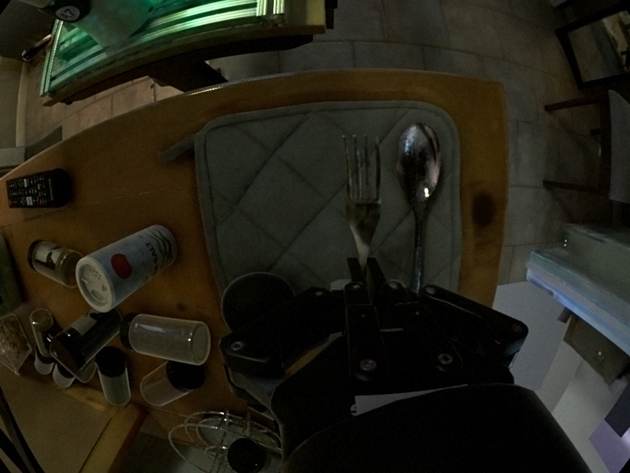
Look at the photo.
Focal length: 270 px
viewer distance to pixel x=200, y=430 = 29.9 centimetres
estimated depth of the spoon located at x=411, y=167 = 18.5 centimetres
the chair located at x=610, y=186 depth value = 55.9 centimetres
